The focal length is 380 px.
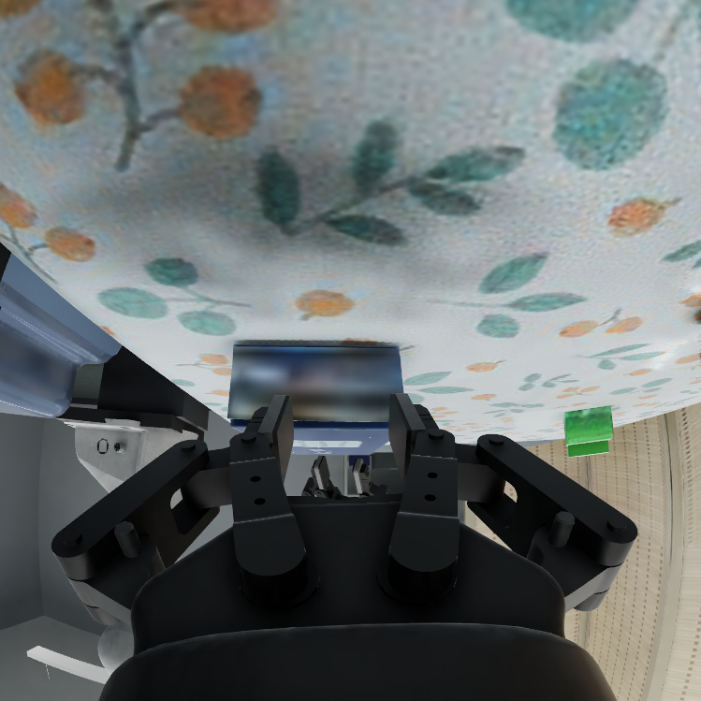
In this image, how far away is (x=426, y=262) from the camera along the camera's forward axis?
0.130m

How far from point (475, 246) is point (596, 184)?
0.046 meters

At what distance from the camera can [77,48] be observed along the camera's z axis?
44mm

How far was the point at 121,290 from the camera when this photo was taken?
0.142m

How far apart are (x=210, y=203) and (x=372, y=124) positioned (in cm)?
5.2

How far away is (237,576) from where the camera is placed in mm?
59

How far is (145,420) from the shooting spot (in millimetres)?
448

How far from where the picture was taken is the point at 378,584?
2.29 inches

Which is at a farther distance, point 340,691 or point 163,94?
point 163,94

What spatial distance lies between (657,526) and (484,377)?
80.0 cm

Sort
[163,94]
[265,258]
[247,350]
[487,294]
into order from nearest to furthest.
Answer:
[163,94], [265,258], [487,294], [247,350]

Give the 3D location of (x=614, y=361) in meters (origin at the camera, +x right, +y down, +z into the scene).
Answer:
(0.194, 0.006, 0.231)

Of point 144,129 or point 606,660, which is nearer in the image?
point 144,129

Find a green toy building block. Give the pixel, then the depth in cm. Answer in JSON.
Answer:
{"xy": [592, 433], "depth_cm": 40.0}

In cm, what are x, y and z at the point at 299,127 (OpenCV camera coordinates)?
(-1.2, -5.1, 7.5)

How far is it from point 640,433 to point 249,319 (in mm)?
999

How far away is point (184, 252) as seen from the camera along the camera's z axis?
0.396 feet

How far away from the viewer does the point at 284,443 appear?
0.132m
